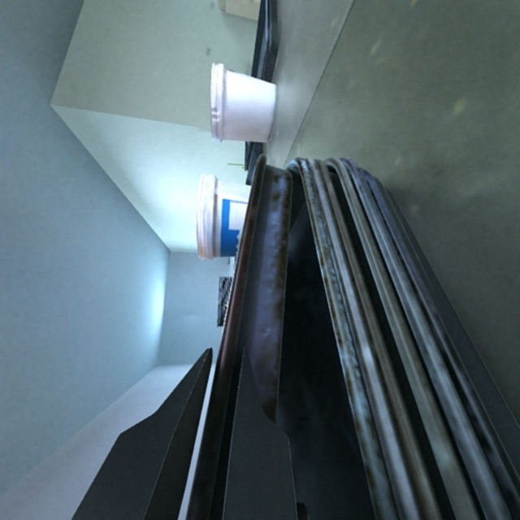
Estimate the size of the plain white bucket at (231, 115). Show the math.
Physical span ≈ 19.3 cm
Opposite edges: (210, 102), (276, 105)
Span in pixels = √((276 − 210)² + (105 − 102)²) = 66 px
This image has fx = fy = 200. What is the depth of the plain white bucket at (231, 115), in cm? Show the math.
Depth = focal length × physical span / span in pixels = 200 × 19.3 / 66 = 58.5 cm
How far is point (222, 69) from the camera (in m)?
0.568
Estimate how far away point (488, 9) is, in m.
0.109
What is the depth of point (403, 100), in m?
0.161
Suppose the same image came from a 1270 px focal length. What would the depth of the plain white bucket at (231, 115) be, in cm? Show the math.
Depth = focal length × physical span / span in pixels = 1270 × 19.3 / 66 = 371.4 cm
